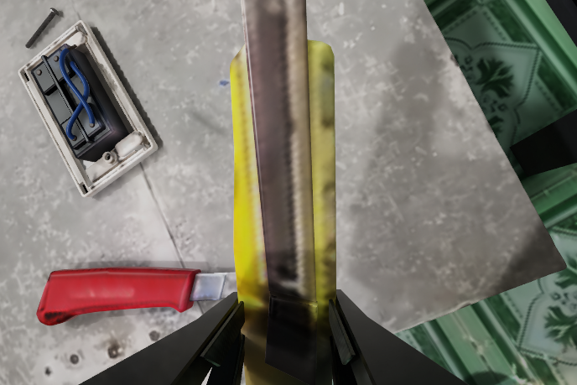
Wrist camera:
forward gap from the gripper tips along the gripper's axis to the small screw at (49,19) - 20.7 centimeters
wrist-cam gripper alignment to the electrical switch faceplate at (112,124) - Left 13.0 centimeters, up 4.7 centimeters
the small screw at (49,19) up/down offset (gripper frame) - Up 11.8 centimeters
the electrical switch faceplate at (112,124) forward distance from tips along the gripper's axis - 14.3 centimeters
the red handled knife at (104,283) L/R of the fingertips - Left
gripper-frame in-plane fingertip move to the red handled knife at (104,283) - Left 13.6 centimeters, down 5.7 centimeters
